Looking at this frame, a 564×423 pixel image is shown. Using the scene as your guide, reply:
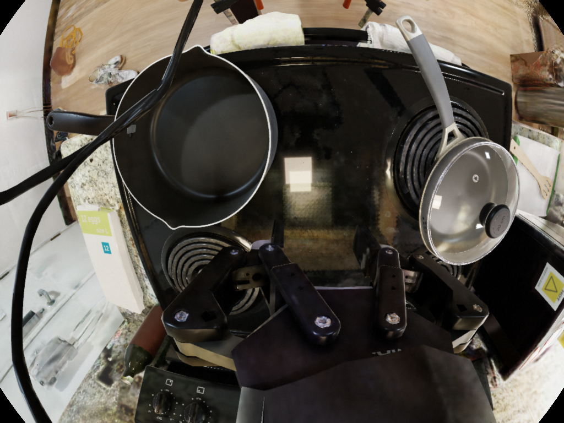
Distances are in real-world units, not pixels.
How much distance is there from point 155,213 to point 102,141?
195 millimetres

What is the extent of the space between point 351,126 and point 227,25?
3.859 ft

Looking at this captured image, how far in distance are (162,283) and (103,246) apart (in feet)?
0.559

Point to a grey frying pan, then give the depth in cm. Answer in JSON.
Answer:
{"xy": [431, 76], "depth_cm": 18.9}

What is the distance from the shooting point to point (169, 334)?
0.068 metres

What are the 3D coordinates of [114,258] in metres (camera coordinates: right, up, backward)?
(-0.387, -0.109, -0.425)

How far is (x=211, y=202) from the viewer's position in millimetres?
335

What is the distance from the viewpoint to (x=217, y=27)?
3.119ft

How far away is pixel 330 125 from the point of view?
1.005 feet

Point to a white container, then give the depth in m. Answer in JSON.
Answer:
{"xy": [113, 265], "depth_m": 0.434}

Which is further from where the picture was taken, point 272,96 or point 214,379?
point 214,379

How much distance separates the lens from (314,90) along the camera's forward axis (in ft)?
0.946

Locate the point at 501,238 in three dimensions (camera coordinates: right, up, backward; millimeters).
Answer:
(384, -48, -268)

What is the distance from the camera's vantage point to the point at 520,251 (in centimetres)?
28.2

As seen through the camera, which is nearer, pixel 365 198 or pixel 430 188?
pixel 430 188

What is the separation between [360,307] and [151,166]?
13.49 inches

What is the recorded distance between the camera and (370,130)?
0.995 feet

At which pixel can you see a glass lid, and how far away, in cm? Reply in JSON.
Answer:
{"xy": [489, 175], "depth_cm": 22.3}

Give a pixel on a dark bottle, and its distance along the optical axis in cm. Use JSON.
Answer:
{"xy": [135, 356], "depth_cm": 38.8}

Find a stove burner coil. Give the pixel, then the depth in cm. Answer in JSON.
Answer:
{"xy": [405, 148], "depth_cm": 29.4}

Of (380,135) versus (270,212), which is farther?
(270,212)

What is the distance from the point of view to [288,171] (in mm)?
337
